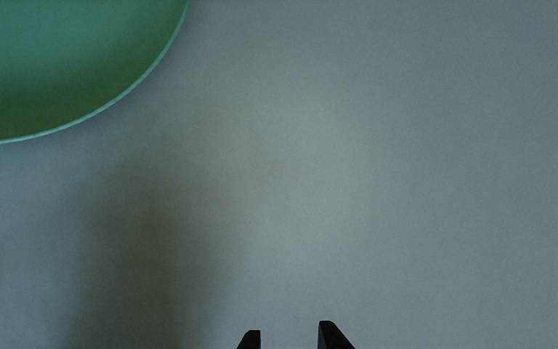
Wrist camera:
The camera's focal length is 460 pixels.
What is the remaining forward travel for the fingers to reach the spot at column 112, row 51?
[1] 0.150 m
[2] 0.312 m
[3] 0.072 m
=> 1
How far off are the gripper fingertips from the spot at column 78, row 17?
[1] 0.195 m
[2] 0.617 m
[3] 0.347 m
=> 1
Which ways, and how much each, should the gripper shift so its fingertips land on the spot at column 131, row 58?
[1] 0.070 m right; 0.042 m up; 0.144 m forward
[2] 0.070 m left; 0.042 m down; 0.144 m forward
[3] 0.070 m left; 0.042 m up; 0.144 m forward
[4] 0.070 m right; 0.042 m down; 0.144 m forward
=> 3
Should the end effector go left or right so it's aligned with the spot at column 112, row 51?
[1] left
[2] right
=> 1
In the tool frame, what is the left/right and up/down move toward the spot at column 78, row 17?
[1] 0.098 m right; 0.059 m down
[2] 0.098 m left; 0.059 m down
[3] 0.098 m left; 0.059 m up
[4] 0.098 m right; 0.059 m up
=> 3
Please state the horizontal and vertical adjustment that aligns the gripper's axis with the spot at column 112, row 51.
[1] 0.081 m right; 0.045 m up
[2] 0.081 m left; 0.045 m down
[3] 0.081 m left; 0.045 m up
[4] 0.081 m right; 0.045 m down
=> 3
